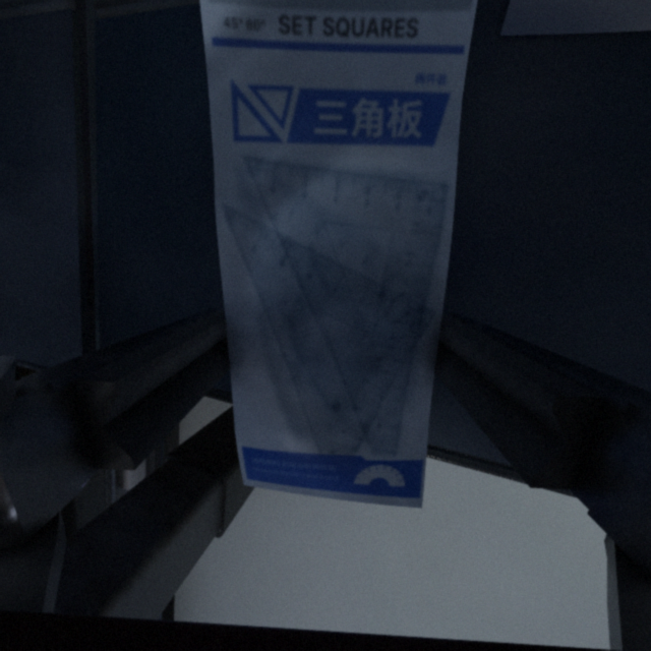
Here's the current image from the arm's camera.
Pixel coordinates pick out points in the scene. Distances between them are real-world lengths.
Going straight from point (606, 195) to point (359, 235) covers 155 mm.
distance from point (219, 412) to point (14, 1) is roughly 1530 mm
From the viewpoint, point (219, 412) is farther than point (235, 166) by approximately 1402 mm.
